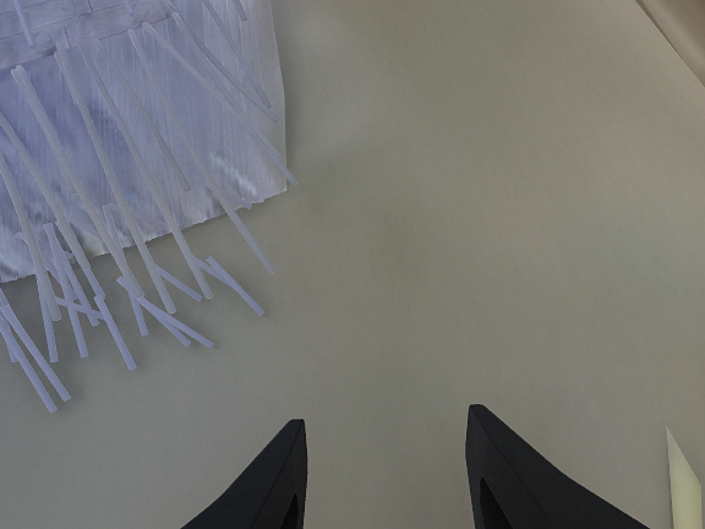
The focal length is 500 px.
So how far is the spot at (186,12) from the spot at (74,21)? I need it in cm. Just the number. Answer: 5.5
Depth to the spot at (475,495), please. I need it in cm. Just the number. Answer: 9.9
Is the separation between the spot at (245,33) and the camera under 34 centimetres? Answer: yes
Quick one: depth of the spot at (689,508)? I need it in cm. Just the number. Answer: 16.8
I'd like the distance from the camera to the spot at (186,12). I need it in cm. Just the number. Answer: 24.8
